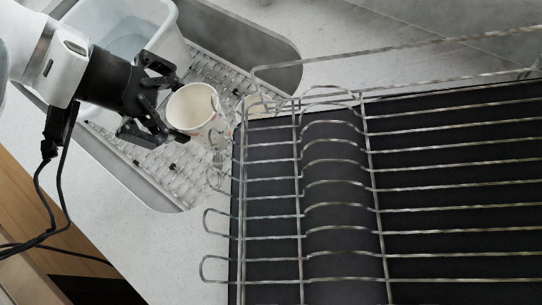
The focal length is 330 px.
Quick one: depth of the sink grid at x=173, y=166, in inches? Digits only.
32.5
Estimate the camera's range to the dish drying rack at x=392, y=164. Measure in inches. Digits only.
16.3
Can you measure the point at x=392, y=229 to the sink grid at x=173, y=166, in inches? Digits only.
23.1
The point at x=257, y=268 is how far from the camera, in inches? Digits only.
16.4
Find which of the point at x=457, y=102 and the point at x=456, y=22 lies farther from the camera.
point at x=456, y=22
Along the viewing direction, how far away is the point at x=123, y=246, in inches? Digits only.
20.9
